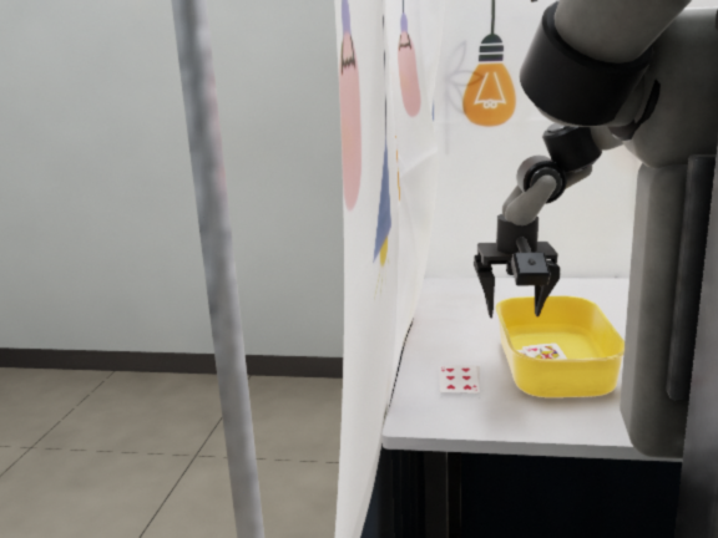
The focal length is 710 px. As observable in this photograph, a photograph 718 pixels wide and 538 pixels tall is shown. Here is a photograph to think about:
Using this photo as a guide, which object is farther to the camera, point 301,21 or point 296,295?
point 296,295

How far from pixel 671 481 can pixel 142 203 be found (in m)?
1.92

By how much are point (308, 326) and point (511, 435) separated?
178.0 centimetres

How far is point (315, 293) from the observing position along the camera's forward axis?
2556 millimetres

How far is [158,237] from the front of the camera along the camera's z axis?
2.59 metres

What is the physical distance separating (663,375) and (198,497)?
5.364 ft

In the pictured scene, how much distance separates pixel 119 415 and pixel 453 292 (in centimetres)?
156.9

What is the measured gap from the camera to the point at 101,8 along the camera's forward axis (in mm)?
2359

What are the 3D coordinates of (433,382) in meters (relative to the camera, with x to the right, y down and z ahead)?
(0.106, 0.163, 1.004)

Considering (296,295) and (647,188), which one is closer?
(647,188)

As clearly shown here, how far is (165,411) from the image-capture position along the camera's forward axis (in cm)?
247.0

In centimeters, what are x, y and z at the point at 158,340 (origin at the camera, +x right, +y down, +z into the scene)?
(-76.3, 27.4, 273.2)

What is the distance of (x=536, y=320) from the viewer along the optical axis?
1.13 meters

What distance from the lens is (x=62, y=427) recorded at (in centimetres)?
240.4

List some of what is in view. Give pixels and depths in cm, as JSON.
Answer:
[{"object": "yellow plastic tray", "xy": [595, 375], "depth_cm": 91.9}]

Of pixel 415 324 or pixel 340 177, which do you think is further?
pixel 340 177

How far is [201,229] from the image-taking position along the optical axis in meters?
0.49

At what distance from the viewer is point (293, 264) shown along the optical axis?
2535 mm
